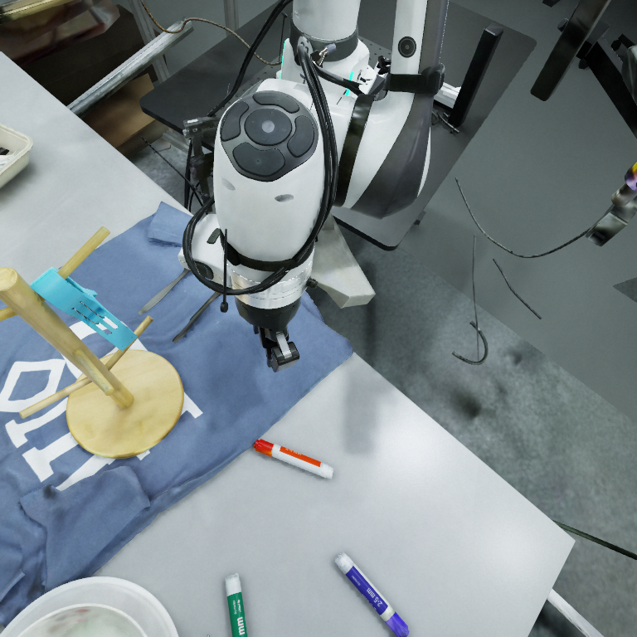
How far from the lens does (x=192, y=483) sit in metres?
0.59

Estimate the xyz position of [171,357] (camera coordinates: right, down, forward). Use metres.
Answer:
(-0.234, 0.061, 0.680)

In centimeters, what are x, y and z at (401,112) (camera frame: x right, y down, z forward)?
(6.8, -16.9, 35.0)

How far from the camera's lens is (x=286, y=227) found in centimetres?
32.5

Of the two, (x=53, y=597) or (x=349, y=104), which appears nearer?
(x=349, y=104)

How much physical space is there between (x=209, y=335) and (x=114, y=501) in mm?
271

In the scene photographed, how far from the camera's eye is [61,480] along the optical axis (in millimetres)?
584

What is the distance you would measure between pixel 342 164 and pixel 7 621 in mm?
639

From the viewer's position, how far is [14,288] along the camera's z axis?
338 mm

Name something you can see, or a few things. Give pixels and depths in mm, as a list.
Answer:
- blue clip (76,297): 386 mm
- green marker (237,598): 534 mm
- blue marker (363,581): 557 mm
- red marker (294,460): 617 mm
- wooden rack (132,391): 640 mm

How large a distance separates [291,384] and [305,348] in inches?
2.61

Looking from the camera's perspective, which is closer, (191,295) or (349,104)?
(349,104)

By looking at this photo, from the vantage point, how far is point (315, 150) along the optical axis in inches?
11.68

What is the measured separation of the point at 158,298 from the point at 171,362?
0.12m

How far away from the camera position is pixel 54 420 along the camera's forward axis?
0.62 metres

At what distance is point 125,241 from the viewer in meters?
0.77

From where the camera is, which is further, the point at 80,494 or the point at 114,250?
the point at 114,250

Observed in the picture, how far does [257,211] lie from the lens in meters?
0.31
